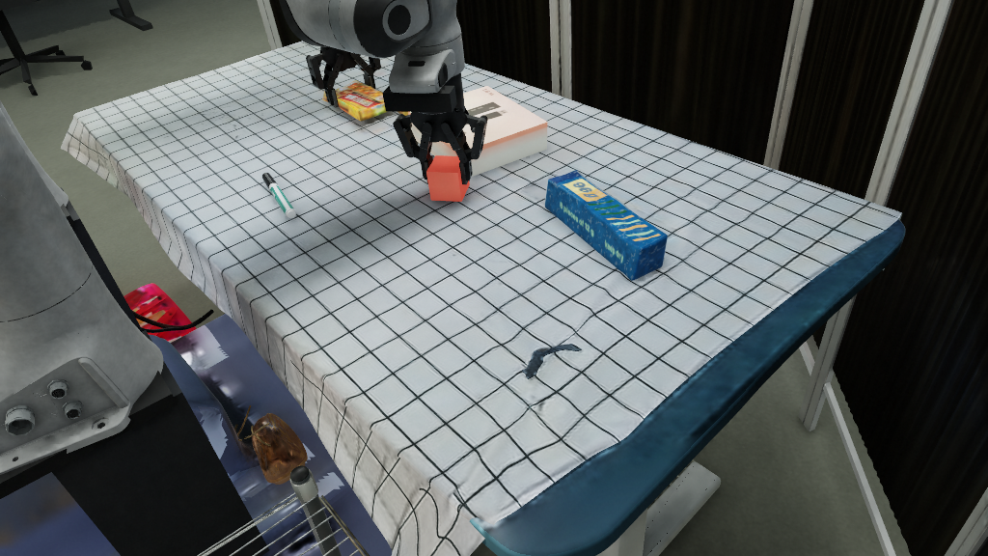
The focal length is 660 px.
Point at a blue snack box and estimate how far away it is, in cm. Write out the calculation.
Location: (616, 228)
Endpoints: (588, 244), (621, 202)
Span in pixels = √((621 - 588)² + (244 - 202)²) = 53 px
Actual span ≈ 6.9 cm
Distance from the camera = focal length · actual span / span in pixels = 660 · 6.9 / 53 = 85.9 cm
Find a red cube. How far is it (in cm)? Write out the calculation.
Location: (439, 175)
Endpoints: (448, 156), (448, 200)
Span in pixels = 200 - 156 = 44 px
Actual span ≈ 6.7 cm
Distance from the camera = focal length · actual span / span in pixels = 660 · 6.7 / 44 = 100.5 cm
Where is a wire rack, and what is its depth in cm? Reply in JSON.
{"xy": [308, 502], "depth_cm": 79.0}
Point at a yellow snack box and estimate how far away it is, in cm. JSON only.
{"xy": [363, 97], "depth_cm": 126.0}
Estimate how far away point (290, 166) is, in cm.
112.8
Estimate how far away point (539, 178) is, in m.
1.029
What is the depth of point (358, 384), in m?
0.716
